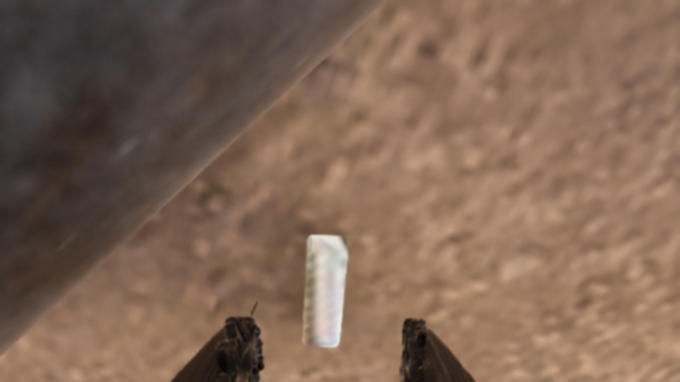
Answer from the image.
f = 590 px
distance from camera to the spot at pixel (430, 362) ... 8.1 cm
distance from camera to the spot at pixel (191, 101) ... 4.3 cm
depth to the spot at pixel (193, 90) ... 4.2 cm
